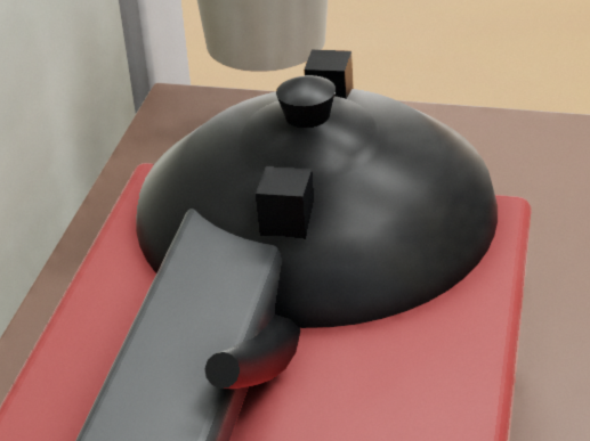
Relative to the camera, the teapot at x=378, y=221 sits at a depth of 299 millimeters.
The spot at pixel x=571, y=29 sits 1721 millimeters from the camera.
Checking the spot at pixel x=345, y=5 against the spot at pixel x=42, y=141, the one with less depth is the spot at pixel x=42, y=141.
